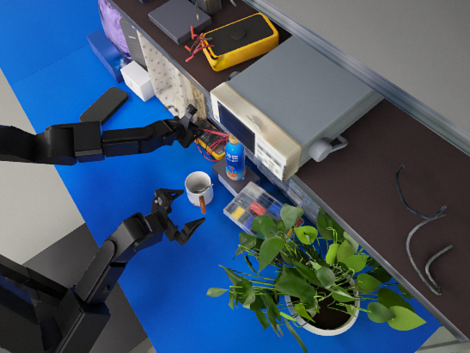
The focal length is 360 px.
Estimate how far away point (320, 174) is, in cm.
67.6
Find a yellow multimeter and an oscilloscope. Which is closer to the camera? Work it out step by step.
Yellow multimeter: pixel (246, 44), depth: about 82.3 cm
Oscilloscope: pixel (286, 133), depth: about 62.0 cm
Compare the depths: 62.0 < 82.3
Answer: oscilloscope
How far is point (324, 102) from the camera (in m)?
0.64
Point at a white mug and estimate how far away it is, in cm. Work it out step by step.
Position in the image: (201, 200)
Edges: (195, 171), (205, 213)
Span in the image = sqrt((205 - 195)^2 + (213 - 171)^2) = 43 px
Real span: about 13.4 cm
Depth = focal length * real span / span in the image = 360 * 13.4 / 43 = 112.2 cm
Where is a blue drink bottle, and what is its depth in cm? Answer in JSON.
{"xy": [239, 171], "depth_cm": 109.4}
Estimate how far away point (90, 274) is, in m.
0.84
